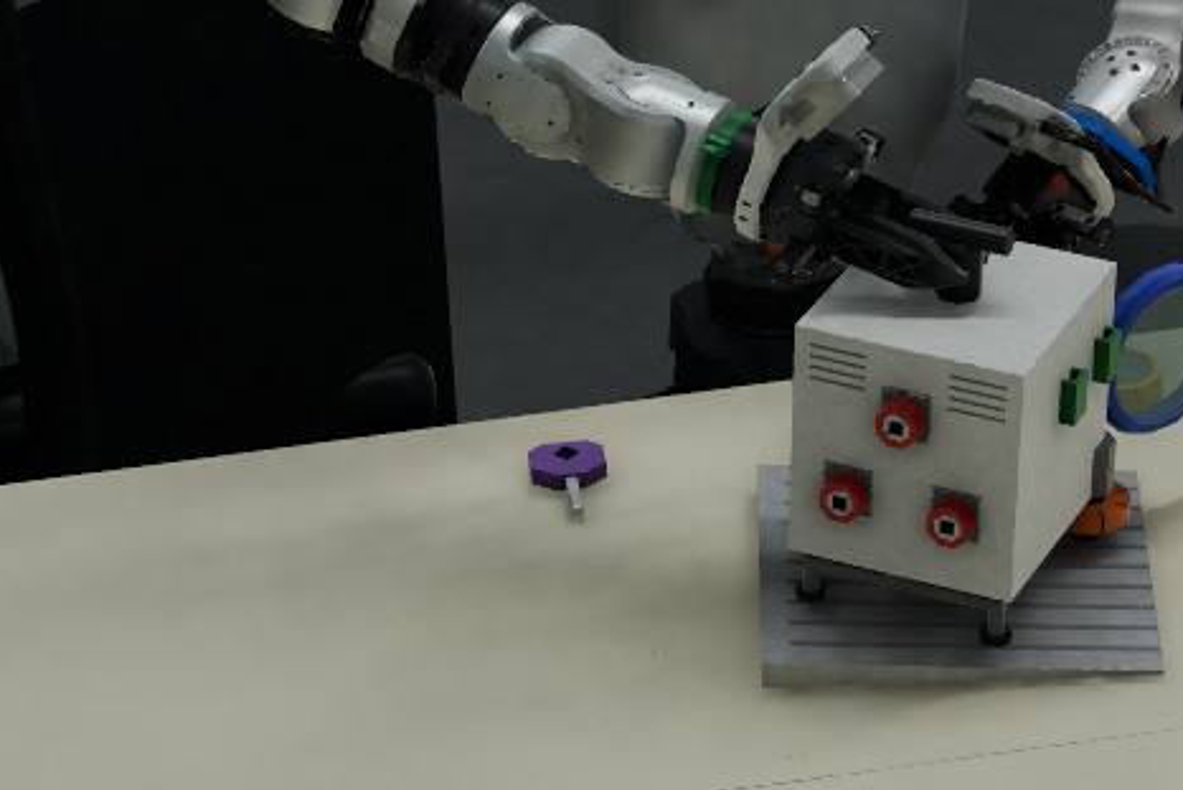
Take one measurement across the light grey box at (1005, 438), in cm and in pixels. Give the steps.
Real size: about 18.7 cm
Endpoints: (971, 606), (1045, 246)
Size in the image = sqrt((1045 - 971)^2 + (606 - 246)^2) = 368 px
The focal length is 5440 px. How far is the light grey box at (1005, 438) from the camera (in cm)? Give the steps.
Depth = focal length * real size / size in the image = 5440 * 18.7 / 368 = 276.4 cm
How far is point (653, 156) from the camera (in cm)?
271.0
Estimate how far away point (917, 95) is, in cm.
302.6
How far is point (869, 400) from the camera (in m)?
2.675
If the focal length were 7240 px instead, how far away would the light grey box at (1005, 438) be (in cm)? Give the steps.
Depth = focal length * real size / size in the image = 7240 * 18.7 / 368 = 367.9 cm
